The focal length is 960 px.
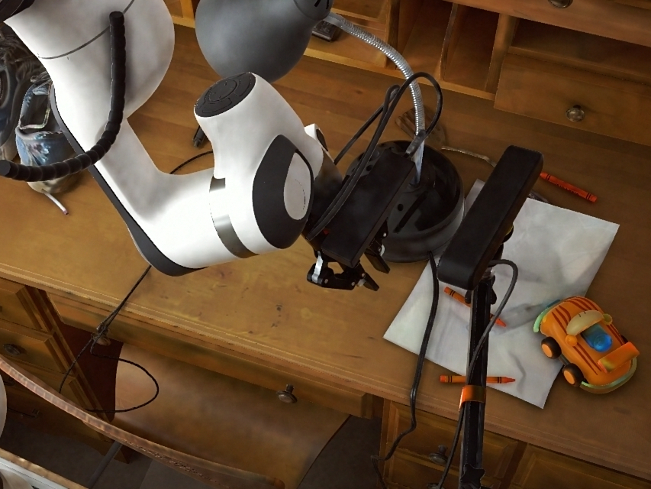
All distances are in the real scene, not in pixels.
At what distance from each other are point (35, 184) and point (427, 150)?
541 mm

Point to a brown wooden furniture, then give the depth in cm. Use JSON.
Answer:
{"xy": [639, 105], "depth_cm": 112.6}

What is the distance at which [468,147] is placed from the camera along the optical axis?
1.374 metres

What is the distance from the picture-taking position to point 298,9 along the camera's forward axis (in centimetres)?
97.4

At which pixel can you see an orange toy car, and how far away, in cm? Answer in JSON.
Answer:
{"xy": [583, 326], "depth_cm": 114.5}

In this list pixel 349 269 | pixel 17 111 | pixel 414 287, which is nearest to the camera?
pixel 349 269

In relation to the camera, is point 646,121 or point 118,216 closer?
point 646,121

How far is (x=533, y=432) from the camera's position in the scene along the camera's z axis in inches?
45.02

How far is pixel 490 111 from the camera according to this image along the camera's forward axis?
1.410 metres

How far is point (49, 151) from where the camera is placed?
1.278m

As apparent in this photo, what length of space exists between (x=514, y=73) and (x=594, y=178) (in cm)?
26.6

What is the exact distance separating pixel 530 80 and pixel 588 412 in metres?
0.406

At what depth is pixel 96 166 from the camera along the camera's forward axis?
881mm

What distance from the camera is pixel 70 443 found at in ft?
6.266

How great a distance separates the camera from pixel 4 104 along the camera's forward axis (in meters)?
1.333

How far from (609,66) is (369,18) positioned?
0.964 ft

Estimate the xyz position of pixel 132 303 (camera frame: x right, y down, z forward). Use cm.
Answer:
(-25.2, 7.7, 124.5)

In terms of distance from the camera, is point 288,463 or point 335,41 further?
point 288,463

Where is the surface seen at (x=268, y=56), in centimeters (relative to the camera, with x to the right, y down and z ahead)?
(-6.1, -20.0, 101.8)

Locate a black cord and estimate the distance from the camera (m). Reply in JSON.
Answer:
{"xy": [433, 271], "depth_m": 1.239}
